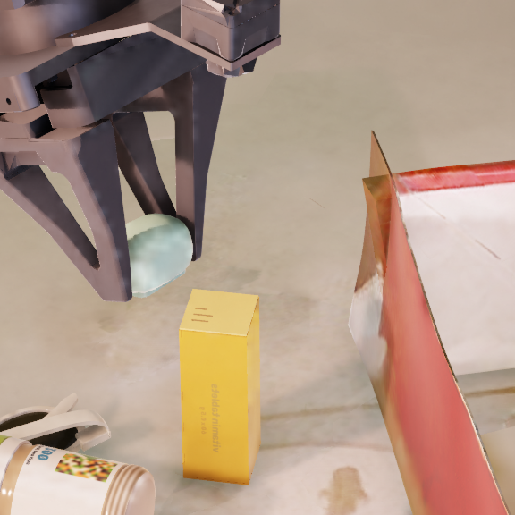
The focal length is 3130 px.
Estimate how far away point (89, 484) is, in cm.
125.4
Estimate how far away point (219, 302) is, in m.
1.287
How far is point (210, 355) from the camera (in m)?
1.279
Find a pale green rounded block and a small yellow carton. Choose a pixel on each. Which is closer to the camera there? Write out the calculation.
Pale green rounded block: at (165, 234), depth ≈ 114.8 cm
Small yellow carton: at (227, 443), depth ≈ 130.4 cm
Compare the depths: 114.8 < 130.4
Answer: pale green rounded block
